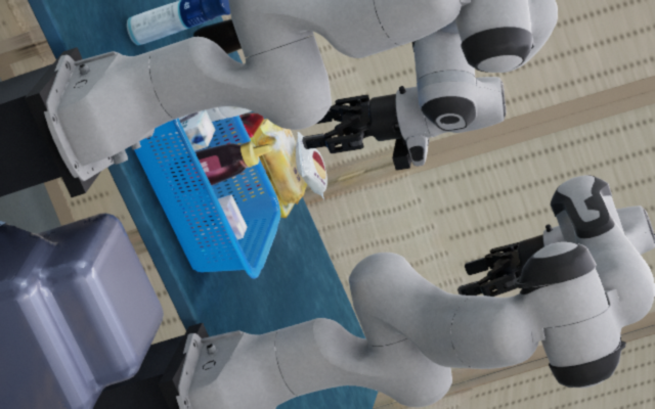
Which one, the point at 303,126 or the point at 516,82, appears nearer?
the point at 303,126

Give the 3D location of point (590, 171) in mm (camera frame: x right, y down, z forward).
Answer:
(532, -67, 4987)

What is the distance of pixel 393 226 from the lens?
16.800 ft

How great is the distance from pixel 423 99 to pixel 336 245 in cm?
122.1

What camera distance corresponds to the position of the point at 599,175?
4.984 metres

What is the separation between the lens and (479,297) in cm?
368.4

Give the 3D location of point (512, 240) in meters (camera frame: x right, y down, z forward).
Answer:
(0.380, 0.075, 5.064)

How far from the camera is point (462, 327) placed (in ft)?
11.977

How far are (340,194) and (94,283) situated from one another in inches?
60.86

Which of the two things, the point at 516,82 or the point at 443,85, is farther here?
the point at 516,82

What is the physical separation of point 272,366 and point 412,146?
0.480 m

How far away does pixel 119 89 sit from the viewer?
3706 mm

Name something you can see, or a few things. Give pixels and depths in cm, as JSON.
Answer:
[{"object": "blue-capped bottle", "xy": [185, 11], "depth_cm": 407.3}, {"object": "blue plastic basket", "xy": [260, 213], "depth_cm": 423.0}]

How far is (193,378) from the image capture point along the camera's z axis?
3862 mm

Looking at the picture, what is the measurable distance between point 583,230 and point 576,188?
0.540ft

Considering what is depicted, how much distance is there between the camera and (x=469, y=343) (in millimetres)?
3641

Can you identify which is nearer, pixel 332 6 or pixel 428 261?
pixel 332 6

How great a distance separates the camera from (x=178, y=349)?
392.0cm
